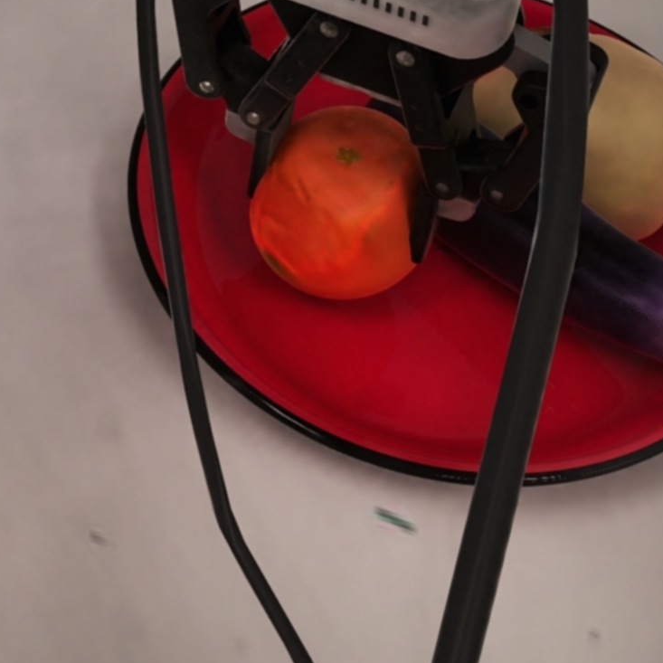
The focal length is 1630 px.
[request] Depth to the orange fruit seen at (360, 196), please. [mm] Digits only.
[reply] 552
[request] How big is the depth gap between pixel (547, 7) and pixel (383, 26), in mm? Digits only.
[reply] 294
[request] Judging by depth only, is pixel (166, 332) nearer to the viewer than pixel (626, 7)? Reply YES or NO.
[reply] YES
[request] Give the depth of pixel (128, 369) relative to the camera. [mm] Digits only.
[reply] 580
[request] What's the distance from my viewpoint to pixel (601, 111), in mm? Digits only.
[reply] 604
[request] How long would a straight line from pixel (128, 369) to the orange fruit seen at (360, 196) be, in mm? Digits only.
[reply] 105
